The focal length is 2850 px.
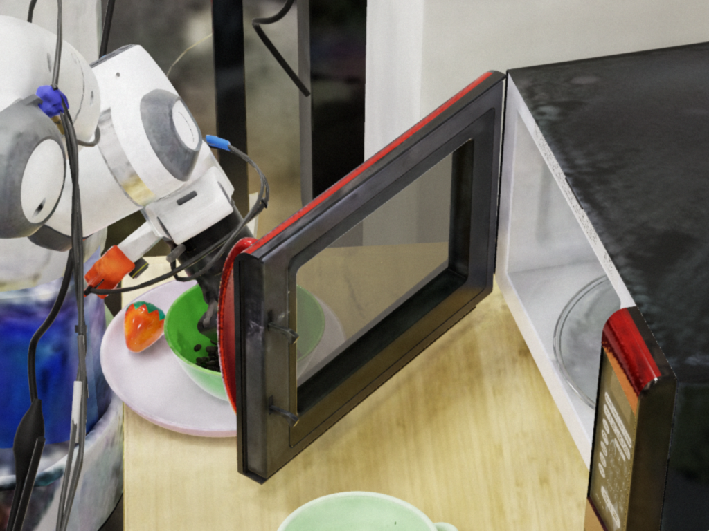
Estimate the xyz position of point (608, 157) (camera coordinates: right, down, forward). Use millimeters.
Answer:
(237, -100, 2659)

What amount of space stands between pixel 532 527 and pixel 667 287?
0.310 m

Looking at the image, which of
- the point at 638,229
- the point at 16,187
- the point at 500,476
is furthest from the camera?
the point at 500,476

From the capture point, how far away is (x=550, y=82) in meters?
2.755

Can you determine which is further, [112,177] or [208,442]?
[208,442]

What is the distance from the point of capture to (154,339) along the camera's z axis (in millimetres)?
2884

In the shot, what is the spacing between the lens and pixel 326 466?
9.050ft

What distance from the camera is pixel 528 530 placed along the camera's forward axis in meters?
2.686

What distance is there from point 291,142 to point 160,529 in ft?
6.373

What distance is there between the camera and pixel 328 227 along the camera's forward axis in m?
2.596

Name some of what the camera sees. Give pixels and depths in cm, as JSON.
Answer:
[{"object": "toy strawberry", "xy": [151, 319], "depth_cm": 287.6}]

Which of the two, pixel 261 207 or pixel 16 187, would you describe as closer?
pixel 16 187

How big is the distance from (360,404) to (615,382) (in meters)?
0.412

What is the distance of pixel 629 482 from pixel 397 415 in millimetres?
391

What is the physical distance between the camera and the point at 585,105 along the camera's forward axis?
2726 mm

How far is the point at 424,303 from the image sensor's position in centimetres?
282.4

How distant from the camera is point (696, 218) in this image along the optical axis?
2.588 meters

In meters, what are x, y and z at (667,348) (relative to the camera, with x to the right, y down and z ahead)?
(0.268, 0.071, 2.443)
